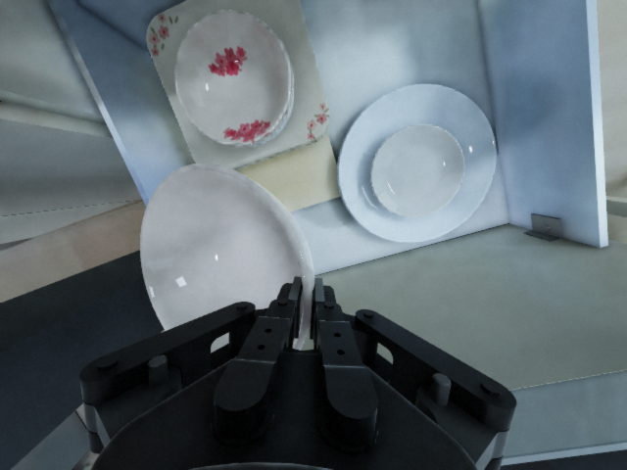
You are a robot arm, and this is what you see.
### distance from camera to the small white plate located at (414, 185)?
40.9 centimetres.

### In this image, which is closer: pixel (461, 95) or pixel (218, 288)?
Pixel (218, 288).

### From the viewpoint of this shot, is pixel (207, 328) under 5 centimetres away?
No.

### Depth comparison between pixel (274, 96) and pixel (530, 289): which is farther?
Pixel (274, 96).

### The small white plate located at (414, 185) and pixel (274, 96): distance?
27.1 centimetres.

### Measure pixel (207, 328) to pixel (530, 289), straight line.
33.2 centimetres.

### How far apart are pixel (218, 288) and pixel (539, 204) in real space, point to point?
47.0 centimetres.

